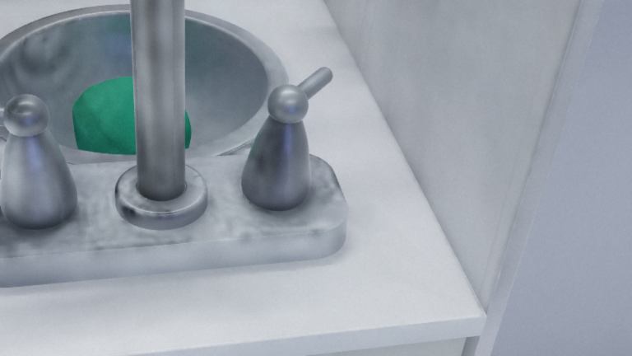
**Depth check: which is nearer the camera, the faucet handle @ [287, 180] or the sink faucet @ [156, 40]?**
the sink faucet

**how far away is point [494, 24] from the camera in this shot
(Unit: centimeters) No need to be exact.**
~33 centimetres

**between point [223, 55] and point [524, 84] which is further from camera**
point [223, 55]

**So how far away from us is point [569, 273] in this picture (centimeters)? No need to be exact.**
~37 centimetres

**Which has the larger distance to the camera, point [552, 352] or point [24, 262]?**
point [552, 352]

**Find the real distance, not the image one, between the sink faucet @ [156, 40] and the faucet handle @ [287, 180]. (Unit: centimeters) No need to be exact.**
~8 centimetres

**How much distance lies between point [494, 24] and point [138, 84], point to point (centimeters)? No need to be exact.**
~14 centimetres

